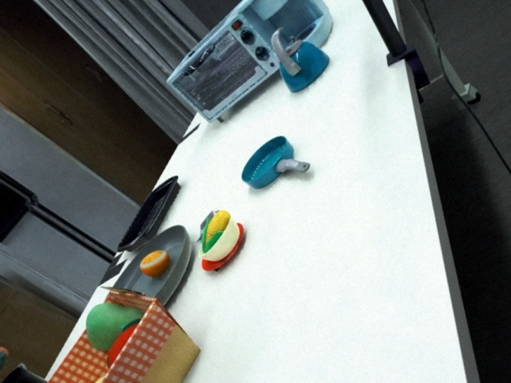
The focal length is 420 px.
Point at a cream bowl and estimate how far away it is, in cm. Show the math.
Location: (219, 254)
Edges: (205, 259), (237, 226)
Size in pixels = √((237 − 205)² + (259 − 226)²) = 46 px
Physical size ≈ 7.0 cm
Distance from the camera = focal length × physical size ÷ size in pixels = 420 × 7.0 ÷ 46 = 63.9 cm
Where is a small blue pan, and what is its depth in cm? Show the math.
Location: (280, 149)
Edges: (251, 187), (294, 149)
Size in pixels = √((294 − 251)² + (187 − 149)²) = 57 px
Physical size ≈ 10.4 cm
Distance from the camera = focal length × physical size ÷ size in pixels = 420 × 10.4 ÷ 57 = 76.6 cm
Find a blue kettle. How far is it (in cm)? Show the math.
Location: (303, 76)
Edges: (272, 36), (315, 80)
Size in pixels = √((315 − 272)² + (80 − 36)²) = 62 px
Physical size ≈ 13.4 cm
Distance from the camera = focal length × physical size ÷ size in pixels = 420 × 13.4 ÷ 62 = 90.8 cm
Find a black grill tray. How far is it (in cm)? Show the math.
Location: (142, 224)
Edges: (130, 251), (174, 176)
Size in pixels = √((174 − 130)² + (251 − 176)²) = 87 px
Physical size ≈ 23.8 cm
Distance from the camera = focal length × physical size ÷ size in pixels = 420 × 23.8 ÷ 87 = 114.9 cm
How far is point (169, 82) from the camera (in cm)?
121.3
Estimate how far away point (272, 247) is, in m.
0.60
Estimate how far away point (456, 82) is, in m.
1.74
